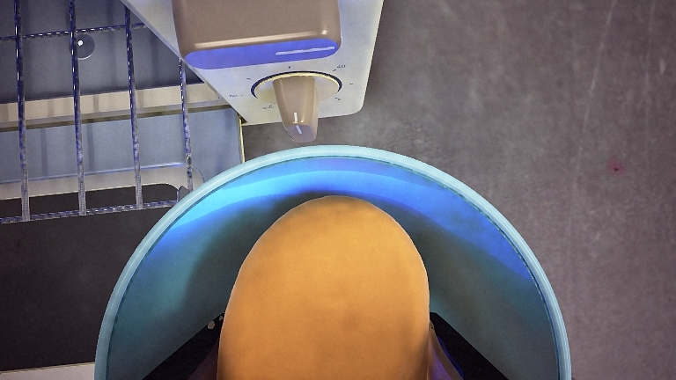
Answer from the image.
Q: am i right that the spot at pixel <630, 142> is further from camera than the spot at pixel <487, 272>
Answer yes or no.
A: Yes
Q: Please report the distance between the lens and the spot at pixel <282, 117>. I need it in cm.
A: 13.8 cm
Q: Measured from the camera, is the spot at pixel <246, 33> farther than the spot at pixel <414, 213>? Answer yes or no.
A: No
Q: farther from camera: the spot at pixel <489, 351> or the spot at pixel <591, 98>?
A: The spot at pixel <591, 98>
